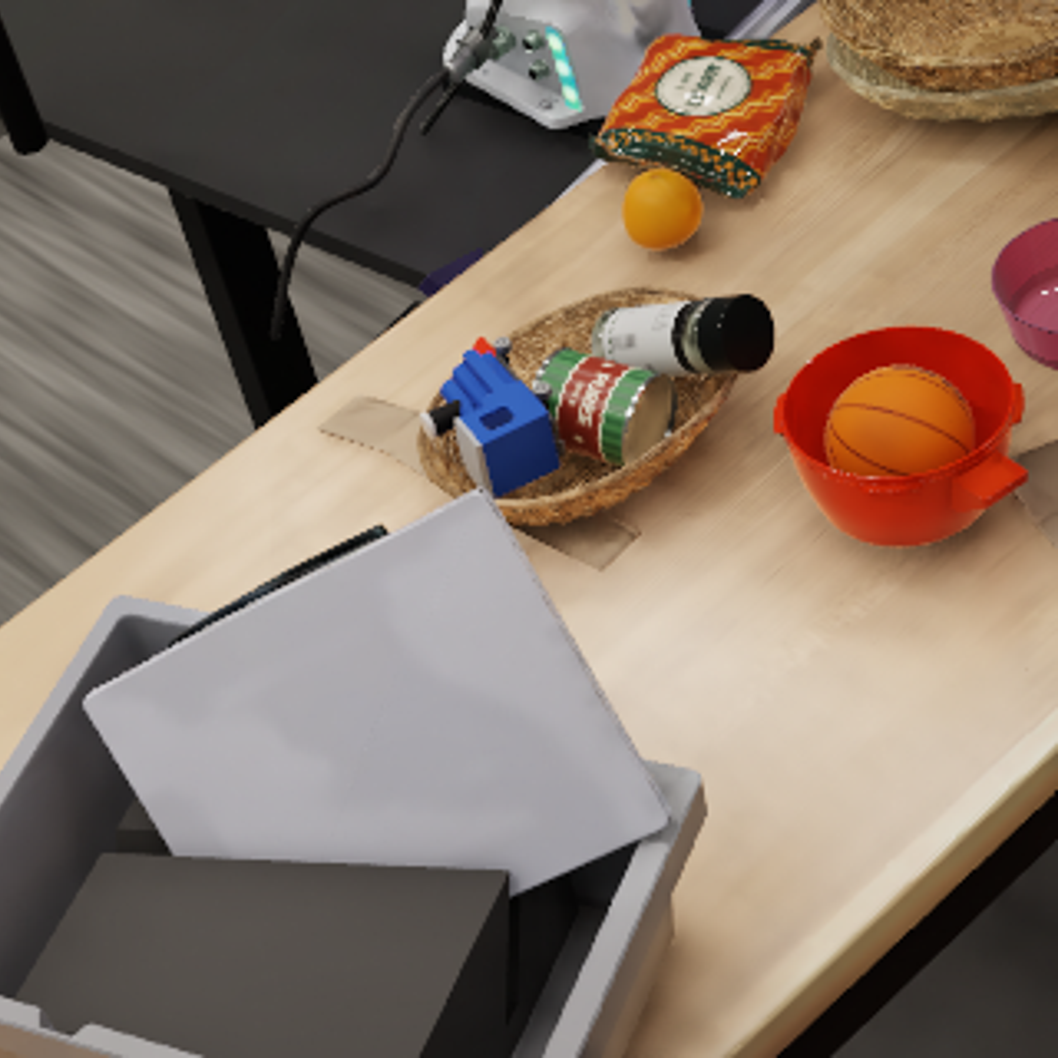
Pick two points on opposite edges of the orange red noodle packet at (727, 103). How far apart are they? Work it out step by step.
Actual size ≈ 12.8 cm
Edge pixels: (634, 76), (799, 125)
Size in the image = √((799 - 634)² + (125 - 76)²) = 172 px
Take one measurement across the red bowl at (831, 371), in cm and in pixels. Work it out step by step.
Actual size ≈ 13.9 cm
Edge pixels: (806, 488), (1011, 374)
Size in the image = √((1011 - 806)² + (488 - 374)²) = 235 px
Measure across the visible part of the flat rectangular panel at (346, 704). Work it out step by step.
Actual size ≈ 17.5 cm
Edge pixels: (274, 577), (439, 865)
Size in the image = √((439 - 274)² + (865 - 577)²) = 332 px
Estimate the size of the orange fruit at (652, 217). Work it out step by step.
Actual size ≈ 5.5 cm
Edge pixels: (631, 239), (689, 182)
Size in the image = √((689 - 631)² + (239 - 182)²) = 81 px
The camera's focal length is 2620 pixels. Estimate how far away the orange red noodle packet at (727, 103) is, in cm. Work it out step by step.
Depth = focal length × actual size / size in the image = 2620 × 12.8 / 172 = 195.0 cm
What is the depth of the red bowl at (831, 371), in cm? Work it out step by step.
Depth = focal length × actual size / size in the image = 2620 × 13.9 / 235 = 155.0 cm
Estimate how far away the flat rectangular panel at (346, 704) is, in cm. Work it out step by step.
Depth = focal length × actual size / size in the image = 2620 × 17.5 / 332 = 138.1 cm
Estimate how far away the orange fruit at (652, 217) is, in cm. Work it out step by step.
Depth = focal length × actual size / size in the image = 2620 × 5.5 / 81 = 177.9 cm
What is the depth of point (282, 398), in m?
3.115
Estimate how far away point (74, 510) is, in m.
3.352
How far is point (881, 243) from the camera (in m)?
1.804
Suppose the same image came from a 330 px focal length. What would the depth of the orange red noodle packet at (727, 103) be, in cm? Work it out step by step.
Depth = focal length × actual size / size in the image = 330 × 12.8 / 172 = 24.6 cm
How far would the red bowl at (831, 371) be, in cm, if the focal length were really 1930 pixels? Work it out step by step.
Depth = focal length × actual size / size in the image = 1930 × 13.9 / 235 = 114.2 cm
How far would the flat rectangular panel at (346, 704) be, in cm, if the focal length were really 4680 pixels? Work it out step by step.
Depth = focal length × actual size / size in the image = 4680 × 17.5 / 332 = 246.7 cm
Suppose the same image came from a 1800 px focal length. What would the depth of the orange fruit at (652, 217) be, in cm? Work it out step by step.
Depth = focal length × actual size / size in the image = 1800 × 5.5 / 81 = 122.2 cm
